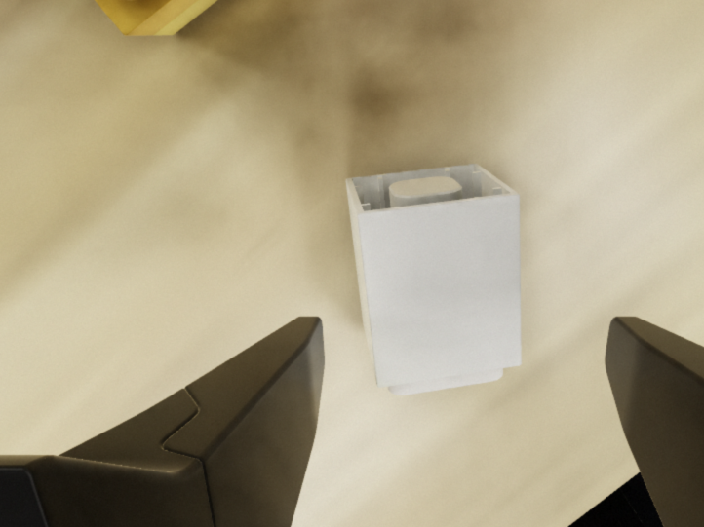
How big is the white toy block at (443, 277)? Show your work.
Physical span ≈ 5.1 cm
Edge pixels: (430, 168), (456, 386)
Apparent span = √((456 - 430)² + (386 - 168)²) = 220 px
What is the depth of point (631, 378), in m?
0.10
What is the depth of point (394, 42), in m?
0.14
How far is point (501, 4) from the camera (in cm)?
13.7
